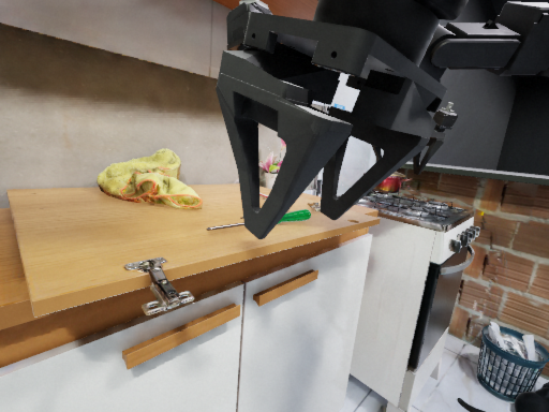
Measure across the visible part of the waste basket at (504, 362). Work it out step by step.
Actual span ≈ 33.8 cm
Edges: (497, 398), (519, 332)
Span in pixels = √((519 - 497)² + (398 - 332)²) = 70 px
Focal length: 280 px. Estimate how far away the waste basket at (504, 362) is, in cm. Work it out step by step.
Distance from the camera = focal length × actual span / span in pixels = 280 × 33.8 / 70 = 135.2 cm
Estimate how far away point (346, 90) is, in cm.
136.5
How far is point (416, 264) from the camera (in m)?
1.02
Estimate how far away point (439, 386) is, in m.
1.37
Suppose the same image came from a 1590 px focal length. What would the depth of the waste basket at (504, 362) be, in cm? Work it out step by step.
Distance from the camera = focal length × actual span / span in pixels = 1590 × 33.8 / 70 = 767.7 cm
